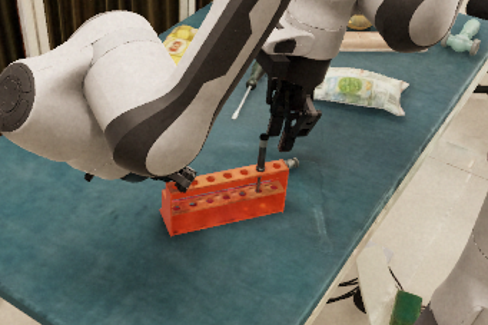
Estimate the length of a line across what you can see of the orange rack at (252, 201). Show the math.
Actual size ≈ 19.3 cm
Edges: (160, 211), (287, 183)
Size in pixels = √((287 − 160)² + (211 − 183)²) = 130 px
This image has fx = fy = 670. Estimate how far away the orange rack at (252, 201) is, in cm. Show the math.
Distance from the camera = focal length × actual size ÷ size in pixels = 670 × 19.3 ÷ 130 = 99.5 cm
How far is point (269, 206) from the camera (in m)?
1.027
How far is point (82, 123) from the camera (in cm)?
67.4
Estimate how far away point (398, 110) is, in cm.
122.4
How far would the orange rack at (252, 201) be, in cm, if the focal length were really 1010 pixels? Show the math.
Distance from the camera = focal length × actual size ÷ size in pixels = 1010 × 19.3 ÷ 130 = 149.9 cm
